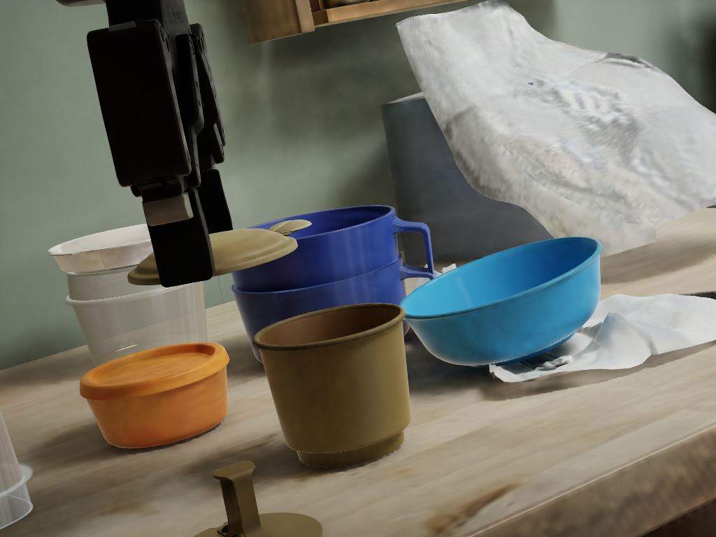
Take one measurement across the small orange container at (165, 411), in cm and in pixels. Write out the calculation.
Physical size ≈ 6.8 cm
Edges: (99, 427), (227, 397)
Size in pixels = √((227 - 99)² + (427 - 397)²) = 131 px
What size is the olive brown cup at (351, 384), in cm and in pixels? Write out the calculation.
Physical size ≈ 6.1 cm
Edges: (273, 400), (407, 373)
Size in pixels = √((407 - 273)² + (400 - 373)²) = 137 px
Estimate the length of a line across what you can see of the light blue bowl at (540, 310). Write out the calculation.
Physical size ≈ 10.0 cm
Edges: (418, 337), (600, 276)
Size in pixels = √((600 - 418)² + (337 - 276)²) = 192 px
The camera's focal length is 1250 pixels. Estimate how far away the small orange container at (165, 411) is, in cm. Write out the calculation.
Depth = focal length × physical size / size in pixels = 1250 × 6.8 / 131 = 64.9 cm
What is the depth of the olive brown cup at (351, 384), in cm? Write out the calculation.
Depth = focal length × physical size / size in pixels = 1250 × 6.1 / 137 = 55.7 cm
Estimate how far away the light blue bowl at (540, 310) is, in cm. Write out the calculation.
Depth = focal length × physical size / size in pixels = 1250 × 10.0 / 192 = 65.1 cm
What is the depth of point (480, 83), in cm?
92.7
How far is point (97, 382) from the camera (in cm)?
66.2
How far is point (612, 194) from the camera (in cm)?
81.7
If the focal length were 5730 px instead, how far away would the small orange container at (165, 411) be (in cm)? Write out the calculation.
Depth = focal length × physical size / size in pixels = 5730 × 6.8 / 131 = 297.4 cm
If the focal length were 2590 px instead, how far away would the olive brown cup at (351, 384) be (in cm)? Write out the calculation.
Depth = focal length × physical size / size in pixels = 2590 × 6.1 / 137 = 115.3 cm
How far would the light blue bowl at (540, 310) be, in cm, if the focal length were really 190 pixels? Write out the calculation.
Depth = focal length × physical size / size in pixels = 190 × 10.0 / 192 = 9.9 cm
